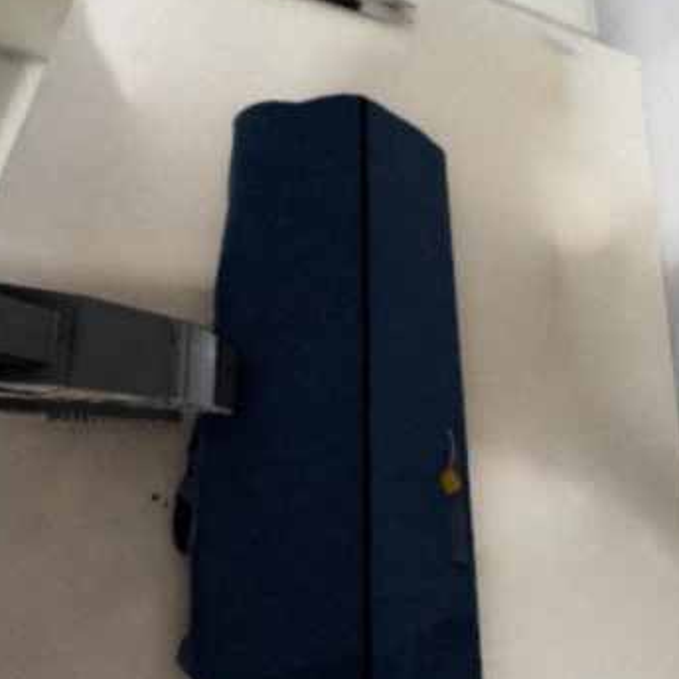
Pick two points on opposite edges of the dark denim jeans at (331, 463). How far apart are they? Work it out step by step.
Real span ≈ 13.5 cm
Opposite edges: (185, 472), (467, 455)
Span in the image = √((467 - 185)² + (472 - 455)²) = 283 px
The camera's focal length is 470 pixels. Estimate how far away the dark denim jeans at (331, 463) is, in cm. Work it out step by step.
Distance from the camera = focal length · real span / span in the image = 470 · 13.5 / 283 = 22.4 cm
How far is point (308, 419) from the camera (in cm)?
19.4
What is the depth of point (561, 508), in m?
0.275
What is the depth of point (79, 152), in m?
0.260
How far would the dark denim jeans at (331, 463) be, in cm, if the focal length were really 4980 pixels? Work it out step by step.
Distance from the camera = focal length · real span / span in the image = 4980 · 13.5 / 283 = 237.6 cm
